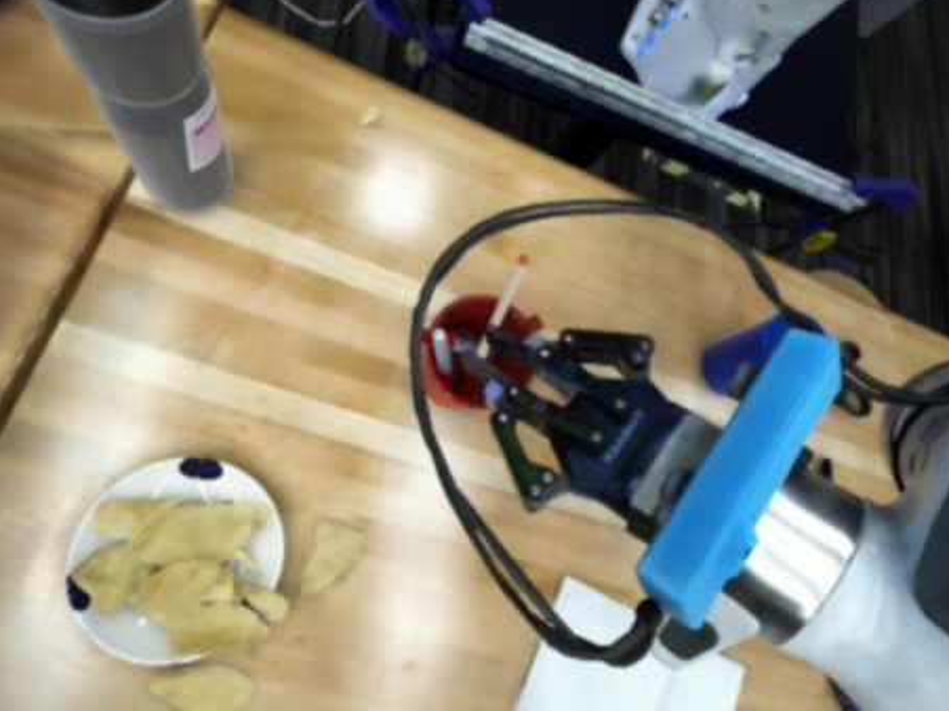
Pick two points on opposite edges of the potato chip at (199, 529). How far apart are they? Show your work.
Actual size ≈ 4.0 cm
Edges: (198, 503), (201, 559)
Size in pixels = √((201 − 198)² + (559 − 503)²) = 56 px
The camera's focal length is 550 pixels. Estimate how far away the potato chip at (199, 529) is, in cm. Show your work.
Distance from the camera = focal length × actual size ÷ size in pixels = 550 × 4.0 ÷ 56 = 39.3 cm
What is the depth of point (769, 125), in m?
0.741
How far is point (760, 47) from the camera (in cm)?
58.6
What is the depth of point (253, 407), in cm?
44.6
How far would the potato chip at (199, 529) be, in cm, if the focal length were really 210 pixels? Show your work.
Distance from the camera = focal length × actual size ÷ size in pixels = 210 × 4.0 ÷ 56 = 15.0 cm
